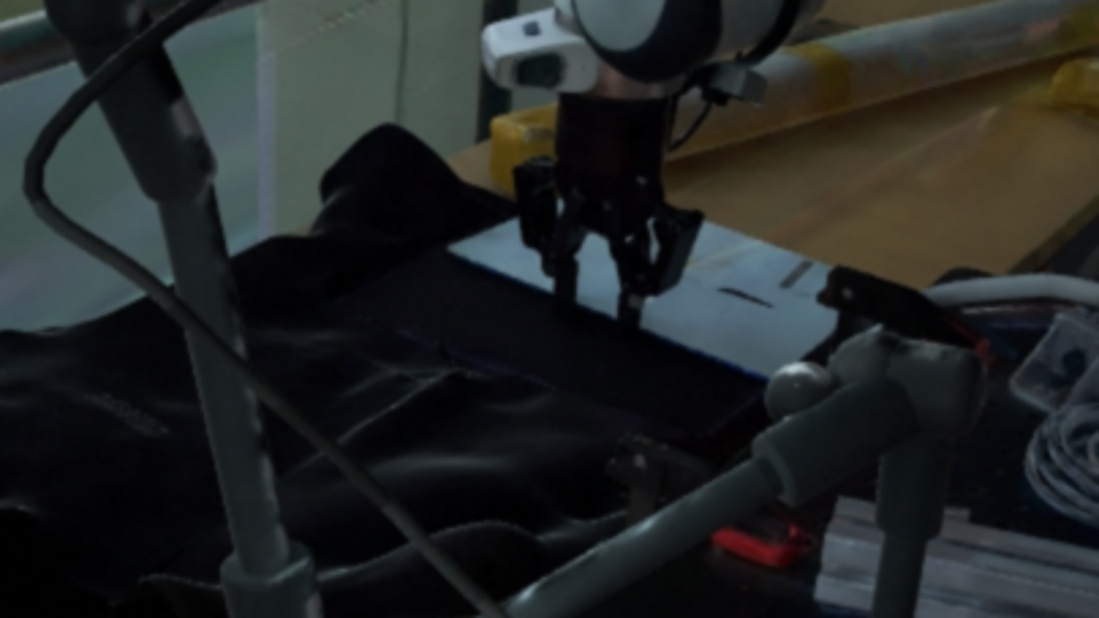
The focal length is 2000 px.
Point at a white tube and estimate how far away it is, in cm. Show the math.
Pixel: (869, 80)
Edge pixels: (878, 24), (897, 95)
Span in the image = √((897 − 878)² + (95 − 24)²) = 73 px
Real span ≈ 7.2 cm
Distance from the camera = focal length × real span / span in the image = 2000 × 7.2 / 73 = 197.3 cm
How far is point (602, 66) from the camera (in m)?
1.262
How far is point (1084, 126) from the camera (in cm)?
193.7
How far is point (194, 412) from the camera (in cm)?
121.8
